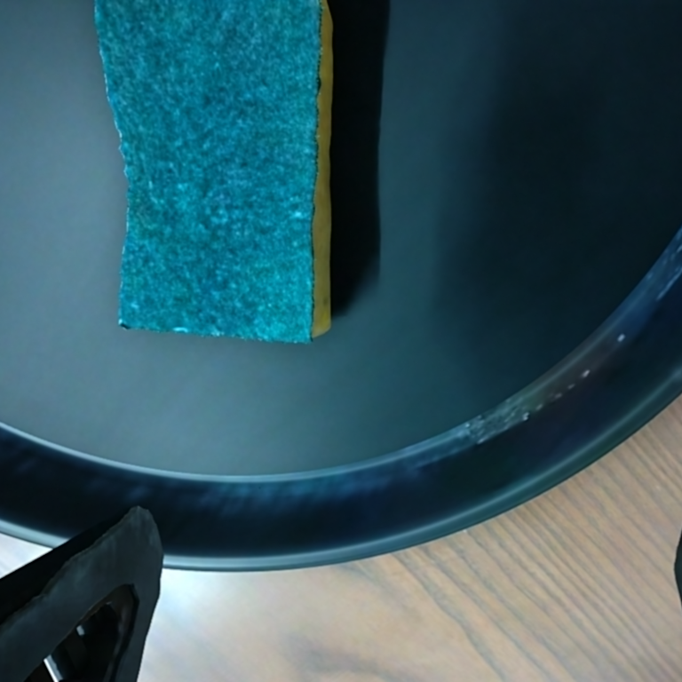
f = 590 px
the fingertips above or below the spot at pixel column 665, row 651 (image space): Above.
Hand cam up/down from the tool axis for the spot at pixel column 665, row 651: Down.
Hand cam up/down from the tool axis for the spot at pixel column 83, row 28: Up.
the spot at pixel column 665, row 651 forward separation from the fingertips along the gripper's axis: 8.5cm.
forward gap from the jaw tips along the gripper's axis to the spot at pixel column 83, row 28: 10.6cm.
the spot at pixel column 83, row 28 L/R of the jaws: Left.
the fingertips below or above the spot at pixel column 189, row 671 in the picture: Above.
